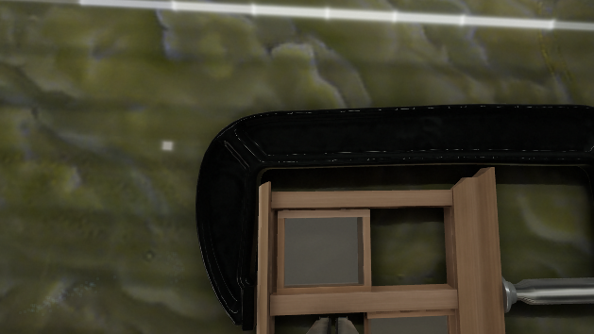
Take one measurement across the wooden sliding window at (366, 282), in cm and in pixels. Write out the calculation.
True size ~ 14.5 cm
Edges: (257, 290), (501, 274)
Size in pixels = sqrt((501 - 257)**2 + (290 - 274)**2) = 245 px
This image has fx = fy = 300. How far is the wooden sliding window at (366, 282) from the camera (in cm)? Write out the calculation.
Depth = focal length * true size / size in pixels = 300 * 14.5 / 245 = 17.8 cm
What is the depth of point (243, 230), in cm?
18.6
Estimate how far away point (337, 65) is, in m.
0.223
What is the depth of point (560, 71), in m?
0.221
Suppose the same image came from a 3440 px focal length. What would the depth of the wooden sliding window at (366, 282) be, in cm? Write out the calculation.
Depth = focal length * true size / size in pixels = 3440 * 14.5 / 245 = 203.6 cm
